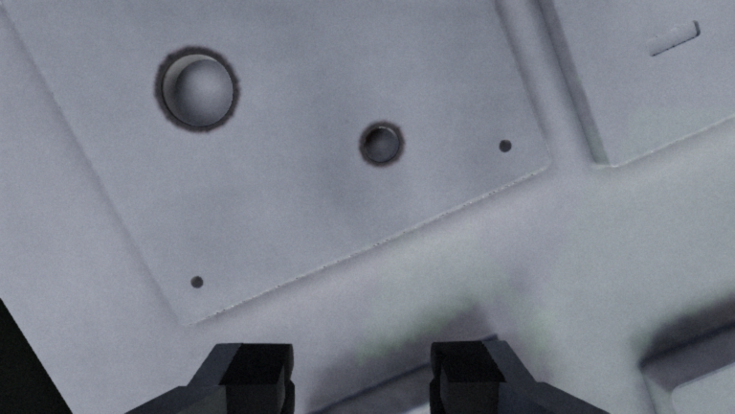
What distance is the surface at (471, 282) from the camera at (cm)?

The camera is 12.8 centimeters from the surface at (471, 282).

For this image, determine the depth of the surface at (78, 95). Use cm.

Approximately 10.7 centimeters.

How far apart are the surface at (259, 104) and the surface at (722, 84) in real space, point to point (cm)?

Roughly 12.1 centimeters in a straight line.

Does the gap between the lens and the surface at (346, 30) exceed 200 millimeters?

no

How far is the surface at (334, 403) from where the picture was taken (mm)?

Somewhere near 132 millimeters.

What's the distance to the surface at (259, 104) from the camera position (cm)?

I'd estimate 10.9 centimeters.

